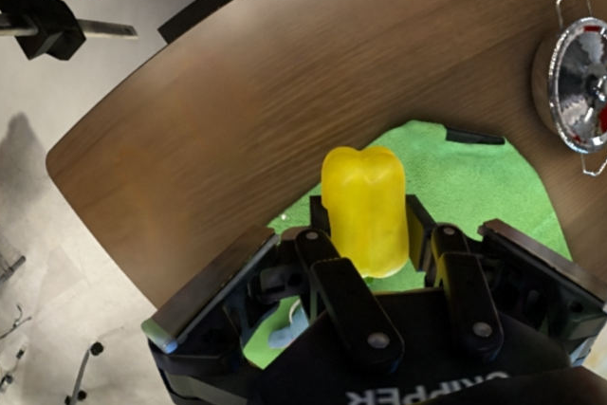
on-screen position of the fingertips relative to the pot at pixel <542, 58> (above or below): below
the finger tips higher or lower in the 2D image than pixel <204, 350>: higher
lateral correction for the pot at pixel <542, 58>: right
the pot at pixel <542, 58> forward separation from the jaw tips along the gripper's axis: 5.9 cm
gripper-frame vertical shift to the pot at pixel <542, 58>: 8.7 cm up
